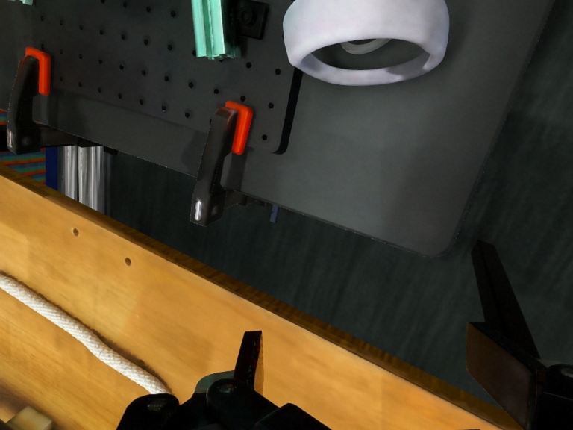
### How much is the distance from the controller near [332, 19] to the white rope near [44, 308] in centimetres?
About 49.2cm

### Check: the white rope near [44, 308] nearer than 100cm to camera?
Yes

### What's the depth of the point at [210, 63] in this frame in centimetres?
About 29.6cm

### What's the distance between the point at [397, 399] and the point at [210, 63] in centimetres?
About 32.9cm

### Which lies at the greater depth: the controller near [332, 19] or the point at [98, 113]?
The point at [98, 113]

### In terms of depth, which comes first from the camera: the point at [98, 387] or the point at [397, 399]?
The point at [397, 399]

